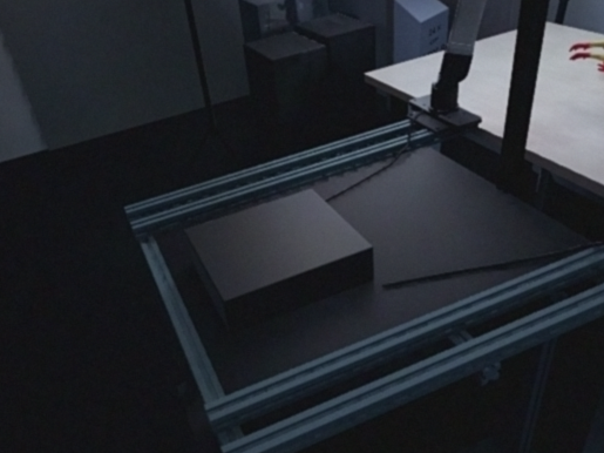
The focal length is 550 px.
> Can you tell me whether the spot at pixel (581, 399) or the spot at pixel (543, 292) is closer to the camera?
the spot at pixel (543, 292)
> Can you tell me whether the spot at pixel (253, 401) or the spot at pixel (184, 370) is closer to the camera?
the spot at pixel (253, 401)
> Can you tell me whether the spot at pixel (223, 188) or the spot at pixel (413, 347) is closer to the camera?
the spot at pixel (413, 347)
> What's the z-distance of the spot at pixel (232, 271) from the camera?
34.3 inches
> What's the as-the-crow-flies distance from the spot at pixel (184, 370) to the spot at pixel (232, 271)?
22.1 inches
